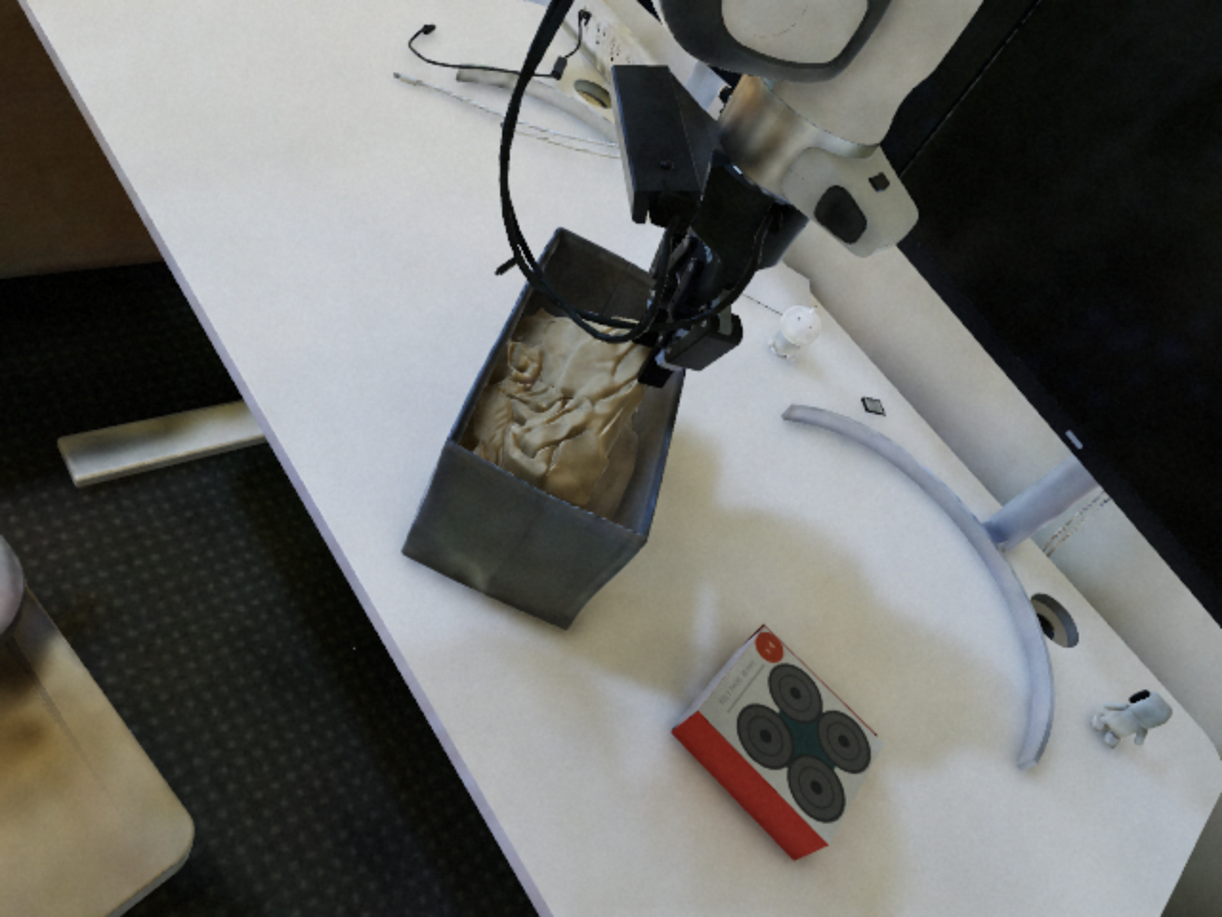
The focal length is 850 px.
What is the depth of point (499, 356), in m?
0.616
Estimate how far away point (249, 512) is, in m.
1.471
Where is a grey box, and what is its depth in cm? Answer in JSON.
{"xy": [468, 499], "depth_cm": 57.2}
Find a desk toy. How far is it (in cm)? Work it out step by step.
Position in the image: (1129, 721)
Edge pixels: (1105, 741), (1156, 693)
Span in pixels = √((1156 − 1105)² + (741 − 693)²) = 70 px
Physical span ≈ 7.0 cm
Depth = focal length × physical span / span in pixels = 850 × 7.0 / 70 = 85.0 cm
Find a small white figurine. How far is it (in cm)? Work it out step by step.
Position in the image: (793, 335)
Edge pixels: (773, 353), (815, 311)
Span in pixels = √((815 − 773)² + (353 − 311)²) = 59 px
Physical span ≈ 6.8 cm
Depth = focal length × physical span / span in pixels = 850 × 6.8 / 59 = 98.0 cm
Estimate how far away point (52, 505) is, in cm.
133.7
